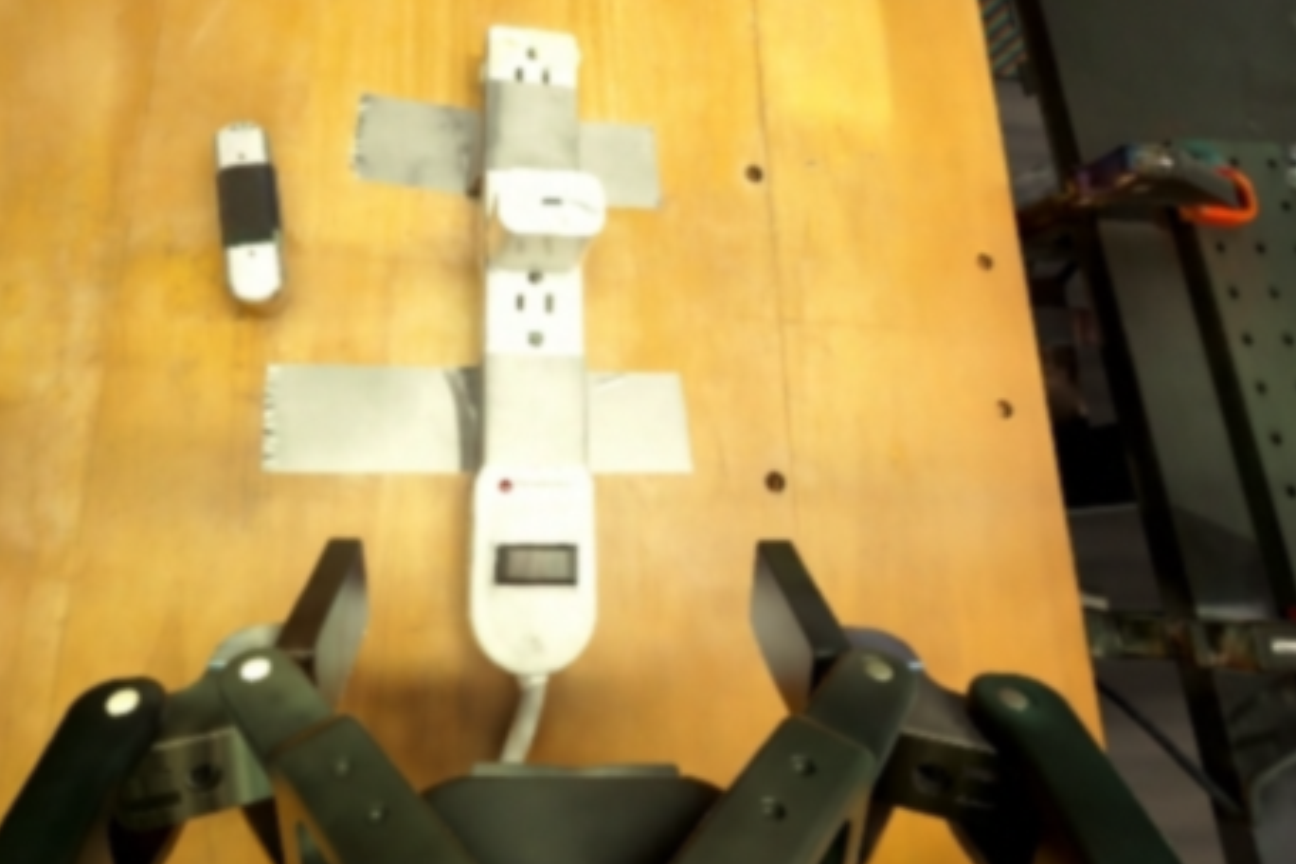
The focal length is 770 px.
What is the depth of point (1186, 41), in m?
0.457
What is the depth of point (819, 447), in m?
0.368
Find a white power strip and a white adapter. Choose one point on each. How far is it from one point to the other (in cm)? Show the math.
White power strip: pixel (561, 515), depth ≈ 31.1 cm
White adapter: pixel (544, 228), depth ≈ 29.7 cm
Gap across the image ≈ 11.3 cm
Depth gap = 31.1 − 29.7 = 1.4 cm
Straight-line distance = √(gap across the image² + depth gap²) = √(11.3² + 1.4²) = 11.4 cm
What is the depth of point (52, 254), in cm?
33.2
